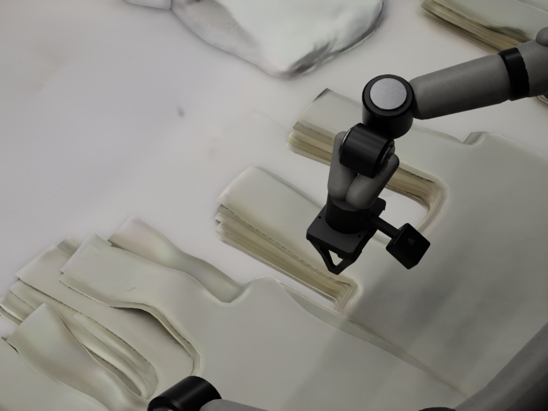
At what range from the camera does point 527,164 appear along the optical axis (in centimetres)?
242.3

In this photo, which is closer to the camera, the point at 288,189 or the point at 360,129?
the point at 360,129

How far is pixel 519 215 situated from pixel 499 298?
0.525 ft

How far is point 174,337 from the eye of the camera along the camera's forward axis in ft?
7.135

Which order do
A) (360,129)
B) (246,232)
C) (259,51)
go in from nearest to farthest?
(360,129) → (246,232) → (259,51)

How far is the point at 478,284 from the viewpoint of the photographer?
2.267m

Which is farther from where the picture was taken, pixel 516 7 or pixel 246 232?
pixel 516 7

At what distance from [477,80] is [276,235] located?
17.53 inches

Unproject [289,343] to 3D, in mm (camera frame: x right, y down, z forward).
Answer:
(21, 186, 2178)

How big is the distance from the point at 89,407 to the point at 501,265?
0.623 m

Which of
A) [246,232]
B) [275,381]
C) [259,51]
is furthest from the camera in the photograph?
[259,51]

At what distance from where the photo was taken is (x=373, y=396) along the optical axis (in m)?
2.138

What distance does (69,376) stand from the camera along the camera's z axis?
6.957 feet

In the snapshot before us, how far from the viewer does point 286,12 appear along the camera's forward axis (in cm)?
256.0

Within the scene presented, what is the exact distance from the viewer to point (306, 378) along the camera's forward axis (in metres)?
2.148

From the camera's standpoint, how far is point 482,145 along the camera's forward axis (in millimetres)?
2438

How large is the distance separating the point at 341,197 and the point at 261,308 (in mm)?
271

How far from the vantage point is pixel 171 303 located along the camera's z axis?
7.151 ft

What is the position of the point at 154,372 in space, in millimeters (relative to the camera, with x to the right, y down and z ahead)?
(-157, 220, 2139)

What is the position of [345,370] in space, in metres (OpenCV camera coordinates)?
(0.095, 0.220, 2.161)

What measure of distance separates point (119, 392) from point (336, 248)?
347 mm

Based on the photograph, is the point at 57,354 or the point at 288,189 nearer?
the point at 57,354

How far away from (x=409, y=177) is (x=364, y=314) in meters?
0.279
